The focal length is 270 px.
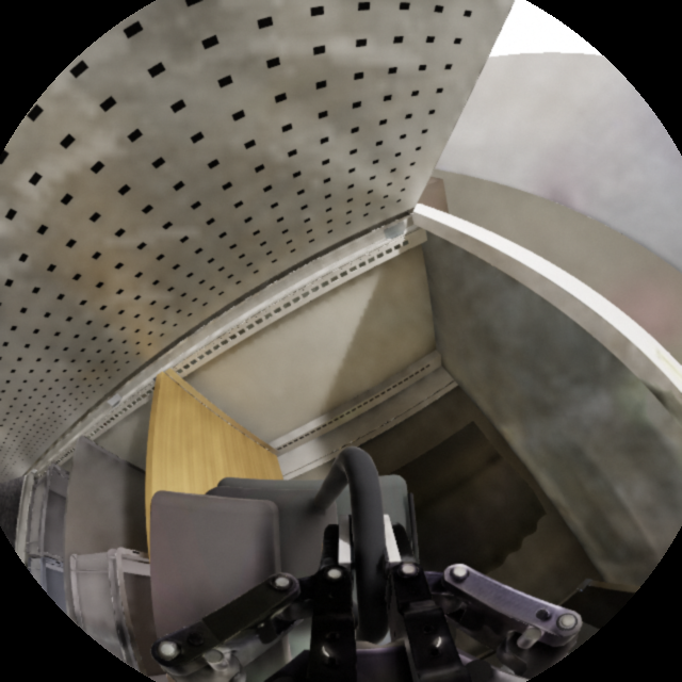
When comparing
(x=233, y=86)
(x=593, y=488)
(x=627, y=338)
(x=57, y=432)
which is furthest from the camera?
(x=57, y=432)

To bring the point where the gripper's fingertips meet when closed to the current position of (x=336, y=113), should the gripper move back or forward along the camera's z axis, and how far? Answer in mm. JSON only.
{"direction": "forward", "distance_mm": 83}

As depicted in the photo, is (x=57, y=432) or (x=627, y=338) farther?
(x=57, y=432)

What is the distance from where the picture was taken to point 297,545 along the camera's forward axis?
6.14 inches

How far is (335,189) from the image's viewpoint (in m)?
0.335

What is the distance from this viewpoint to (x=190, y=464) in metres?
0.482

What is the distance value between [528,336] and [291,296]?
0.515 m

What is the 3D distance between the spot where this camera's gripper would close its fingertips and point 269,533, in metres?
0.066

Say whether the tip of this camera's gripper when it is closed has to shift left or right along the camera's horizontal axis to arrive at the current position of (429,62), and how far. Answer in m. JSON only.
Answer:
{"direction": "right", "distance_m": 0.079}

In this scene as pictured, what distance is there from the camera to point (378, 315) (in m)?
0.775

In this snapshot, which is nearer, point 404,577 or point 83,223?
point 404,577

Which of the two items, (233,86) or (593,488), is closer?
(233,86)

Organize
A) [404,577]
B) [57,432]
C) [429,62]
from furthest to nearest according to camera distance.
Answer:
[57,432] → [429,62] → [404,577]

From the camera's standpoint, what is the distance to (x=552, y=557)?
1.378 feet

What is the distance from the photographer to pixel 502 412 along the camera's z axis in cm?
68.7

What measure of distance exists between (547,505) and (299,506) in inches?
33.56

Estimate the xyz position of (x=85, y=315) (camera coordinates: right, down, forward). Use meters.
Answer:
(-0.337, -0.033, 0.238)

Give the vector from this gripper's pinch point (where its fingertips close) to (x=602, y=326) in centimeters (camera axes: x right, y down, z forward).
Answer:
(34.3, -11.5, 12.4)

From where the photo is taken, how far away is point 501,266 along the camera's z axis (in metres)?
0.401

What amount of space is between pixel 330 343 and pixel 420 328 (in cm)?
32.3

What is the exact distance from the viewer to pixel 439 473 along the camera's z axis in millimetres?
614

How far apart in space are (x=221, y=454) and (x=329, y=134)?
0.728 meters

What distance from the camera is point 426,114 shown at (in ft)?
0.786

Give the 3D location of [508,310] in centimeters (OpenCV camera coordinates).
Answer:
(34.2, -6.2, 46.8)

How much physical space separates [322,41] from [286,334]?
63.2 centimetres

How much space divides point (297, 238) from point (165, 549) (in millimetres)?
436

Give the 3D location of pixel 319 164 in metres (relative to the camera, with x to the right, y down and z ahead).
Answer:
(-0.026, -0.208, 0.268)
